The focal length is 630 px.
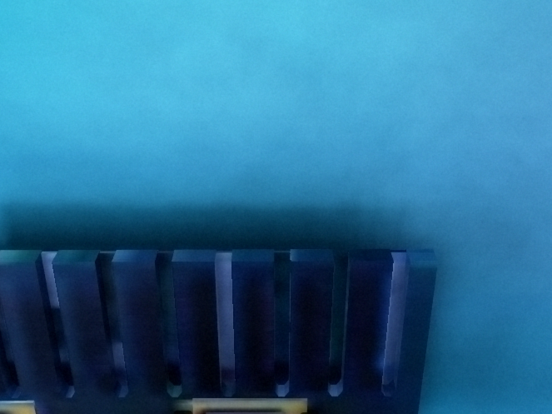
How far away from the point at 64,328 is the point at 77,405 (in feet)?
0.062

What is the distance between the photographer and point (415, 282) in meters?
0.114

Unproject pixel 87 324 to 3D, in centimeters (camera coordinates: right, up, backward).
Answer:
(-3.5, -2.2, -11.8)

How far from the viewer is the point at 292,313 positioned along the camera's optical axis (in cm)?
11.7

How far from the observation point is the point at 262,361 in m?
0.122

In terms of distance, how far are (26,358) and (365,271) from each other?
0.066 metres

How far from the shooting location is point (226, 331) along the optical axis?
0.403ft

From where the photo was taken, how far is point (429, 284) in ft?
0.375

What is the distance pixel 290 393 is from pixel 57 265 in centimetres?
5.1

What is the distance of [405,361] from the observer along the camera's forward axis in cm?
12.3

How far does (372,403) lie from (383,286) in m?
0.028

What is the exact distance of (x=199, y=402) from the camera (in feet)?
0.414

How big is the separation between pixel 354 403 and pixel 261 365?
2.1 cm

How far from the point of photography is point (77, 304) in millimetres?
116

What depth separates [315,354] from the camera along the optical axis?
12.2 centimetres

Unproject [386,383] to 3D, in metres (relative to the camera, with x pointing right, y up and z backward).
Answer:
(0.022, -0.036, -0.129)

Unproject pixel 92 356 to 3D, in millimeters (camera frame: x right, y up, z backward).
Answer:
(-35, -28, -121)
